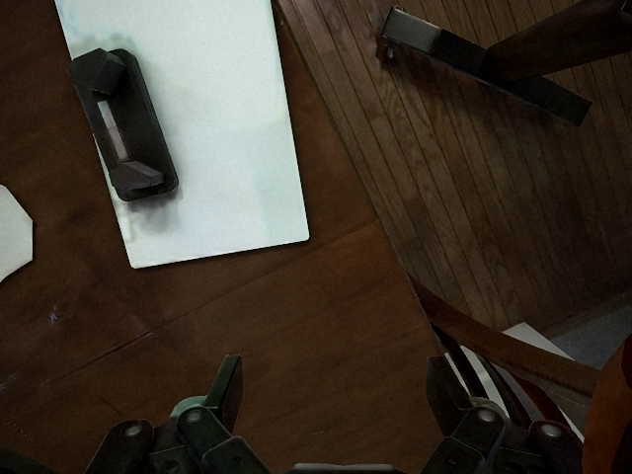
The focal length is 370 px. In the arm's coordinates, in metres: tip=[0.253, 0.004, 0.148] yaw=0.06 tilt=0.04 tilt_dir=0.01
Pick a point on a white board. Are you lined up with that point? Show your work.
White board: at (173, 179)
Where the gripper would land: (313, 242)
Offset right in the image ≈ -0.143 m
Offset up in the image ≈ 0.073 m
Image right, in the arm's axes = (cos(yaw), sin(yaw)) = (cos(0.06), sin(0.06)) = (0.998, 0.060)
Image up, in the arm's axes = (-sin(yaw), cos(yaw)) = (-0.060, 0.998)
Move = offset right × image right + offset up × image up = -0.143 × (0.998, 0.060) + 0.073 × (-0.060, 0.998) = (-0.147, 0.064) m
Goal = tip + move = (0.253, 0.004) + (-0.147, 0.064) = (0.106, 0.068) m
Length of the move = √((-0.147)² + 0.064²) = 0.160 m
Lined up (within 0.02 m)? 0.160 ≥ 0.02, so no
